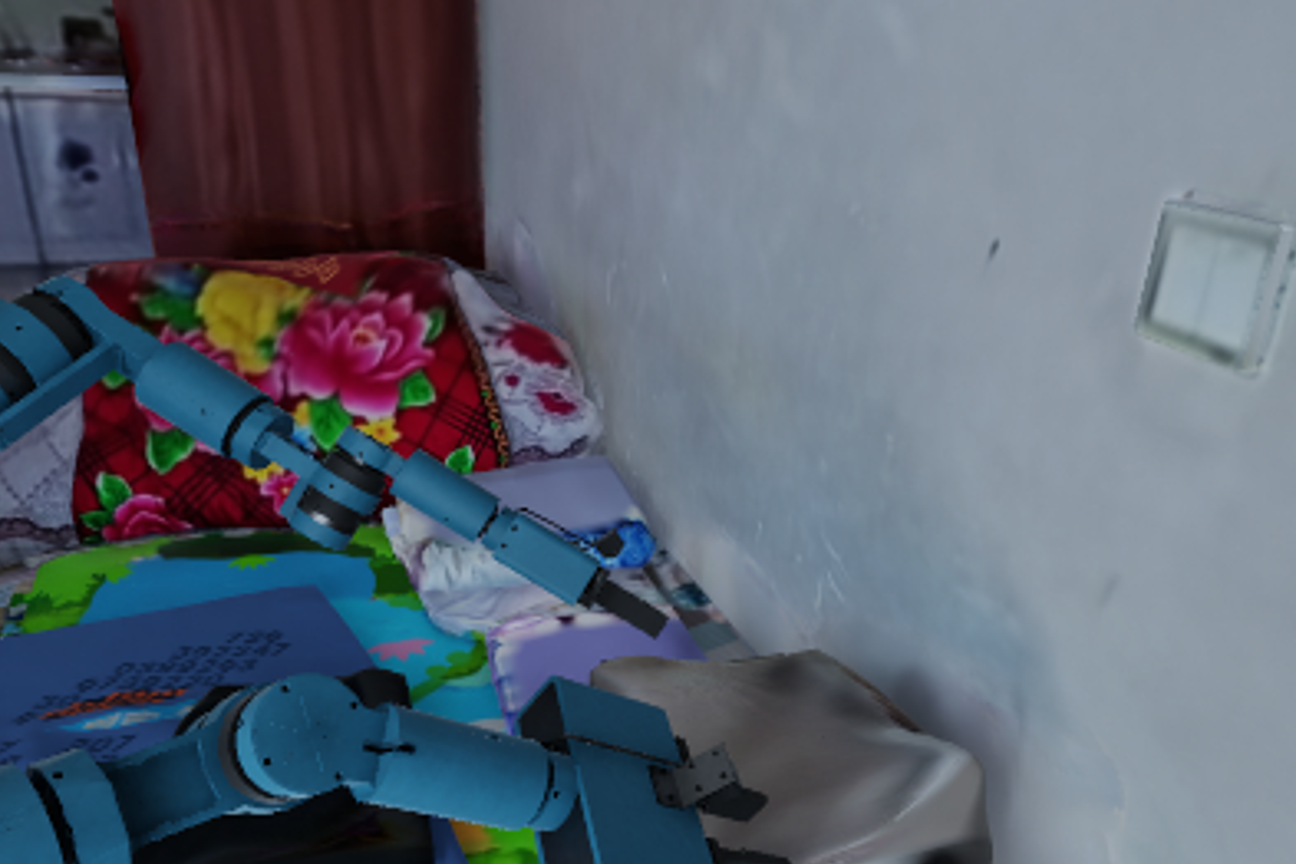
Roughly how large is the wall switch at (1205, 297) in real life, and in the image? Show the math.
Actual size ≈ 8.2 cm
Edge pixels: (1190, 352), (1230, 211)
Size in the image = √((1230 - 1190)² + (352 - 211)²) = 147 px
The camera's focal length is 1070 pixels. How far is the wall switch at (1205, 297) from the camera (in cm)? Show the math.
Distance = focal length × actual size / size in the image = 1070 × 8.2 / 147 = 59.7 cm
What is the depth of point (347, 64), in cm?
191.9
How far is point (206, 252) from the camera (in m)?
1.949
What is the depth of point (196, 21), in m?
1.793
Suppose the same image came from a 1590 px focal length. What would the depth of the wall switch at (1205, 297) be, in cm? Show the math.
Distance = focal length × actual size / size in the image = 1590 × 8.2 / 147 = 88.7 cm
